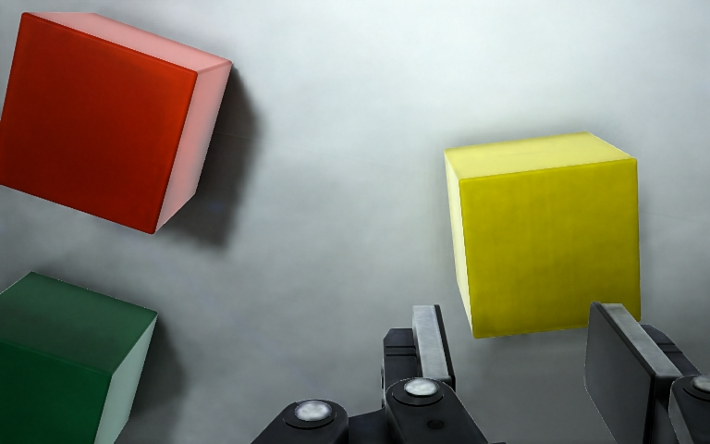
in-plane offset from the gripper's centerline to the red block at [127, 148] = Left 10.2 cm, then up 3.7 cm
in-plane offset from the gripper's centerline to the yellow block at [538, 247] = Right 1.4 cm, then up 0.9 cm
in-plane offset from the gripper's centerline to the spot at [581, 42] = Right 3.5 cm, then up 6.4 cm
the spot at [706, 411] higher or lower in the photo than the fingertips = Lower
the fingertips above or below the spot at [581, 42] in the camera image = Below
